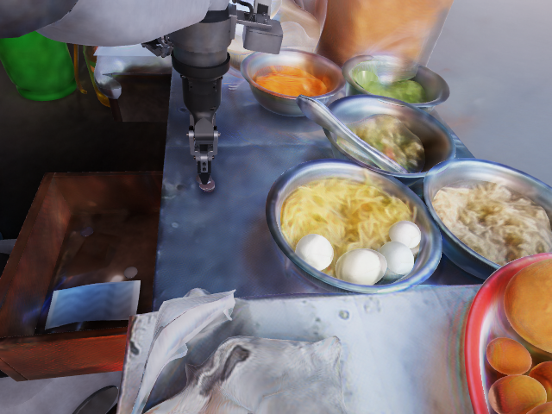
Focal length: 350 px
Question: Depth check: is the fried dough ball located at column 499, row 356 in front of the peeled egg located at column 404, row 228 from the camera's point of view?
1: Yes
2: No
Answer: 1

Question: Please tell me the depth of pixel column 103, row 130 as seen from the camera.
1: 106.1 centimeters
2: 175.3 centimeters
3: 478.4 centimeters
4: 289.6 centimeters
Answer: 2

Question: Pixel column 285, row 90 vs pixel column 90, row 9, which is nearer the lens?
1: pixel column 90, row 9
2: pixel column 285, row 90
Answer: 1

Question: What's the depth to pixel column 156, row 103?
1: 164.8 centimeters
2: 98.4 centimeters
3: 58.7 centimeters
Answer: 2

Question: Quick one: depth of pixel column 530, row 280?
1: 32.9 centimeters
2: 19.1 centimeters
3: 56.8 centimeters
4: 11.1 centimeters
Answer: 1

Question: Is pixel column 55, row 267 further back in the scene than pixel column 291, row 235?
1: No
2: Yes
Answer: 2

